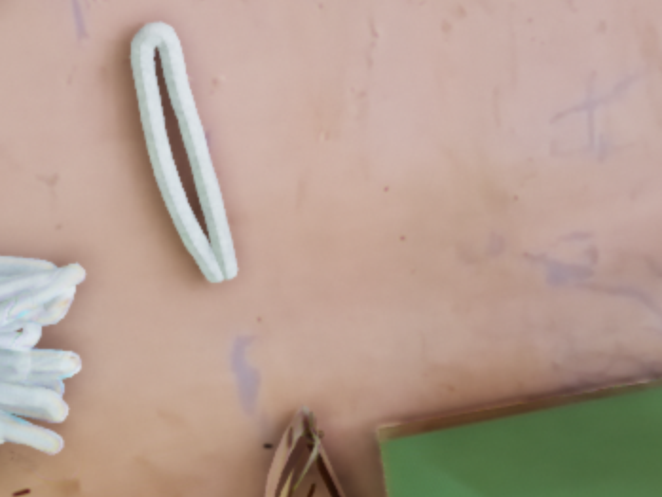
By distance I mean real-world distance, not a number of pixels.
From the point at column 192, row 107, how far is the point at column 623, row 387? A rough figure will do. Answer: 20 centimetres
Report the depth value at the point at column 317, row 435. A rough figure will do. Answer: 38 centimetres
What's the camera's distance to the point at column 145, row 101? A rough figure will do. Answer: 33 centimetres
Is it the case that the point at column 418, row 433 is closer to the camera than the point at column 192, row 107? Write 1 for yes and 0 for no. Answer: 0
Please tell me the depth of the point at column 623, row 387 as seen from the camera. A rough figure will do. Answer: 39 centimetres
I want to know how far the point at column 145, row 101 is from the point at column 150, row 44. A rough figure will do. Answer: 2 centimetres
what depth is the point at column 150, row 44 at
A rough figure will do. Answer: 32 centimetres
